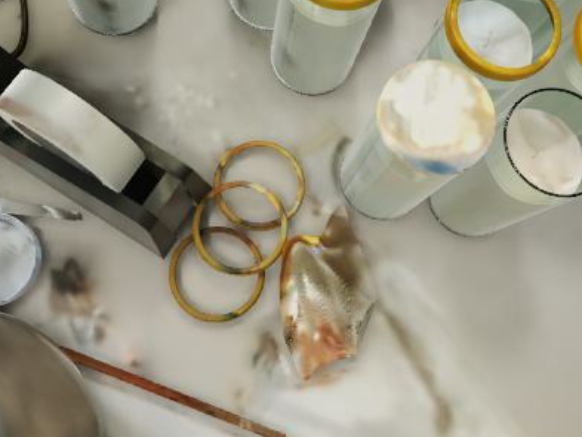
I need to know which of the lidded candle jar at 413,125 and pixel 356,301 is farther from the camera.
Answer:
pixel 356,301
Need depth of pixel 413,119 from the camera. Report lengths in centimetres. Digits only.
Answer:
34
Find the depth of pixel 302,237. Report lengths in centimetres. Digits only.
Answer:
45
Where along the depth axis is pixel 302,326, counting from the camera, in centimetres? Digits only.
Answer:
44
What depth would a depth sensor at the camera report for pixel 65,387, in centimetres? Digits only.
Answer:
40
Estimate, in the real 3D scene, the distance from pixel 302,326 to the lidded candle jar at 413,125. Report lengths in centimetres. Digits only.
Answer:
18
